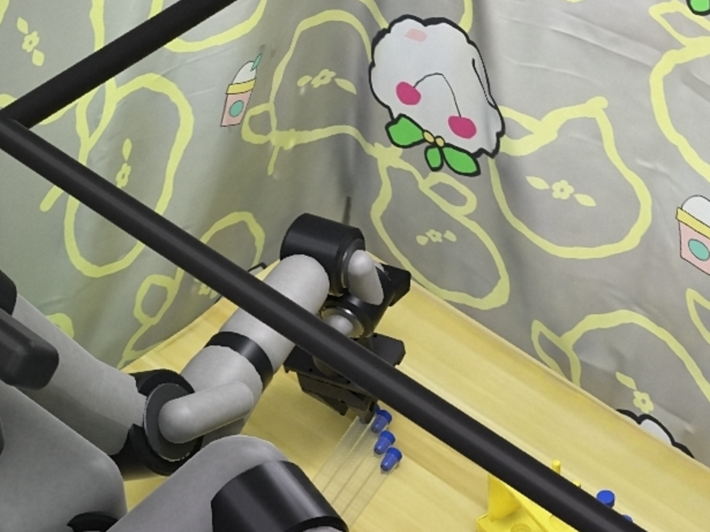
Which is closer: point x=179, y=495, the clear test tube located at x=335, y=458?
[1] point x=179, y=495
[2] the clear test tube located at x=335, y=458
[1]
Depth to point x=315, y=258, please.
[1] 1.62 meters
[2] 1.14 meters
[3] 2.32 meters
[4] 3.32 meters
[3]
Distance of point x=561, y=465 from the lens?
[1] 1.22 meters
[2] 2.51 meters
[2]
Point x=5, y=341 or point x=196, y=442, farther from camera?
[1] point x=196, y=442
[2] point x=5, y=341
[1]
